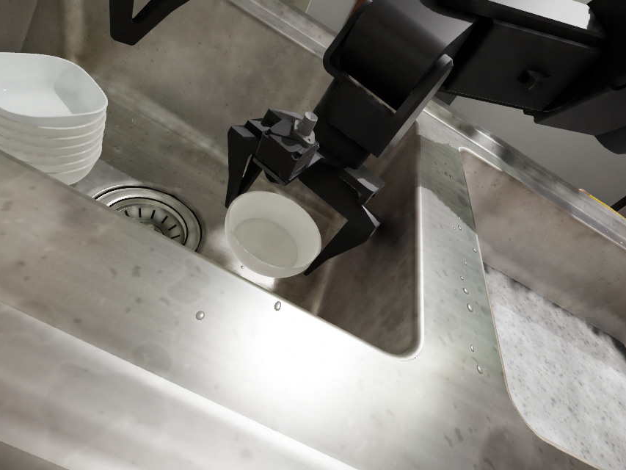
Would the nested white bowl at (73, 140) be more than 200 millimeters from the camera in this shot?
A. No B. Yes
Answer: B. Yes
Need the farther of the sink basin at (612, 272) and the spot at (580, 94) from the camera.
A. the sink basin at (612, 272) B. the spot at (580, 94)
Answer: A. the sink basin at (612, 272)
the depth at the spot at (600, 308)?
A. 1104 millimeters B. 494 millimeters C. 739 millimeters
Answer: B. 494 millimeters
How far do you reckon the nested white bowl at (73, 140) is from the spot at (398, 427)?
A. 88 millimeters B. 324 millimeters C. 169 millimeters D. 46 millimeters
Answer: B. 324 millimeters
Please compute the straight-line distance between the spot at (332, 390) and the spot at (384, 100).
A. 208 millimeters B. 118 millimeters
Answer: A. 208 millimeters
